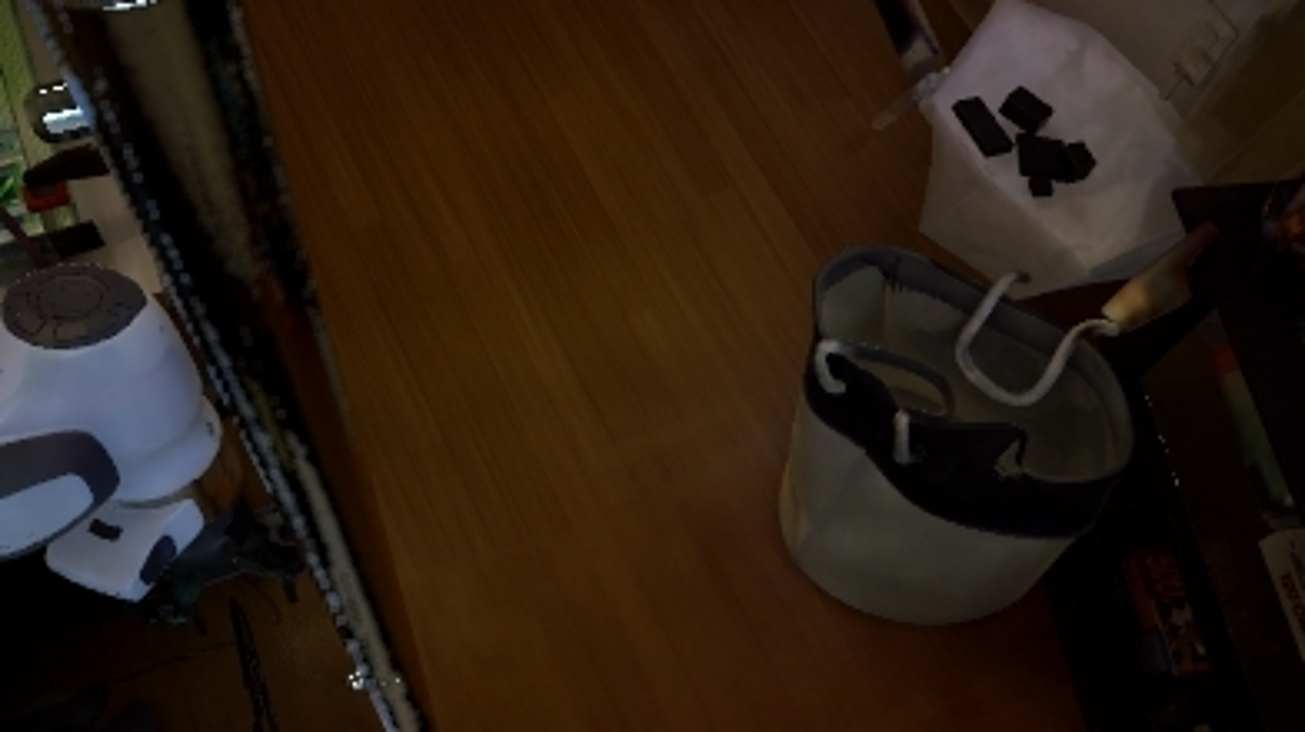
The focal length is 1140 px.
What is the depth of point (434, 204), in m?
1.858
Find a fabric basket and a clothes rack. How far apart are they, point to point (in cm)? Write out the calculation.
Fabric basket: at (907, 470), depth ≈ 134.8 cm
Clothes rack: at (211, 214), depth ≈ 16.7 cm
Difference in the image plane ≈ 42.0 cm
Depth difference = 134.8 − 16.7 = 118.1 cm
Distance = √(difference in the image plane² + depth difference²) = √(42.0² + 118.1²) = 125.3 cm
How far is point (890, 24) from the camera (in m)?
2.043
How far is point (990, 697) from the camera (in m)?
1.598
